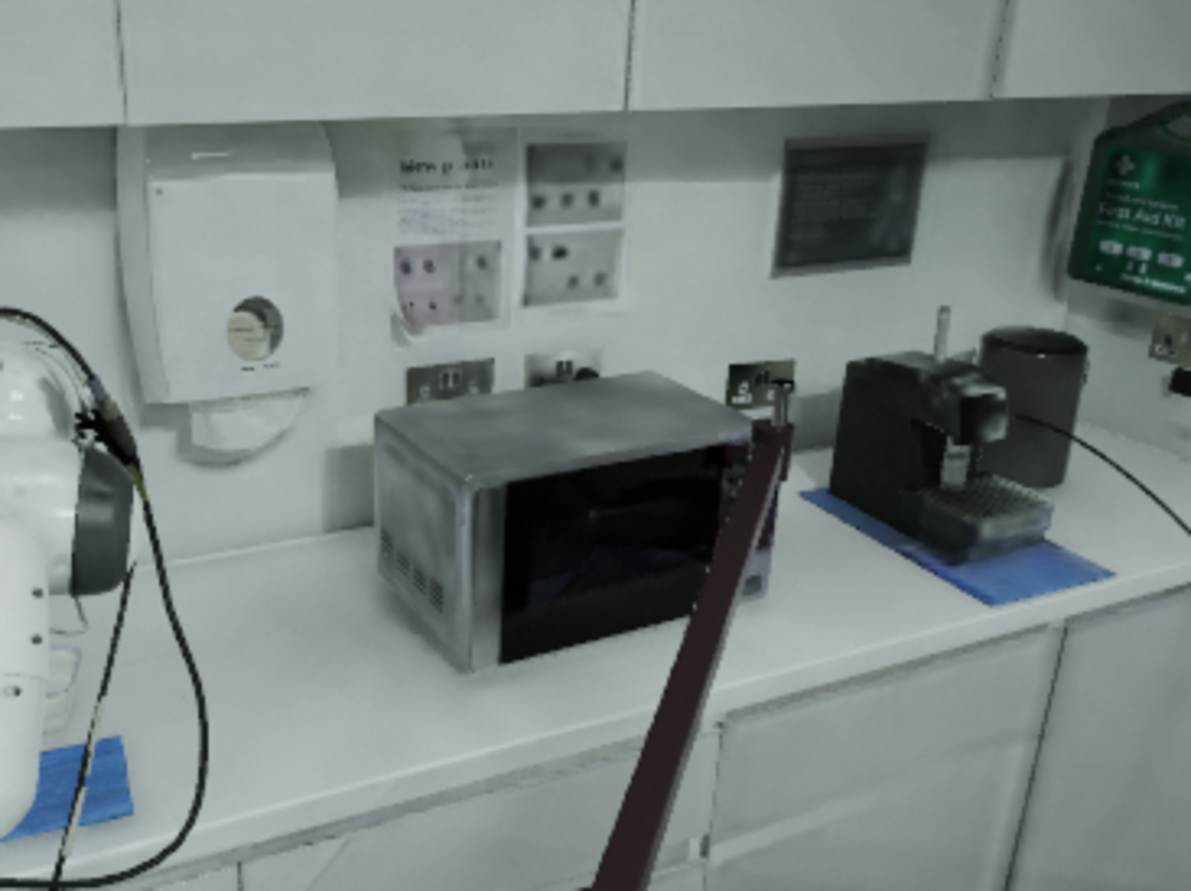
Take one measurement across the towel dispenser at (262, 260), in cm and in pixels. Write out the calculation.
Real size ~ 27.6 cm
Endpoints: (120, 264), (340, 259)
Apparent size = sqrt((340 - 120)**2 + (264 - 259)**2) = 220 px
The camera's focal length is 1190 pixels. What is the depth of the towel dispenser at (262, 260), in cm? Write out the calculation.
Depth = focal length * real size / apparent size = 1190 * 27.6 / 220 = 149.3 cm
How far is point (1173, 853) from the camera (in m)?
2.06
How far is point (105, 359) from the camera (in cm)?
155.1
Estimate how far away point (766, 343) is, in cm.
202.5
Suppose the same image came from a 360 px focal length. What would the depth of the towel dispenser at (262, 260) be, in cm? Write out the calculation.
Depth = focal length * real size / apparent size = 360 * 27.6 / 220 = 45.2 cm
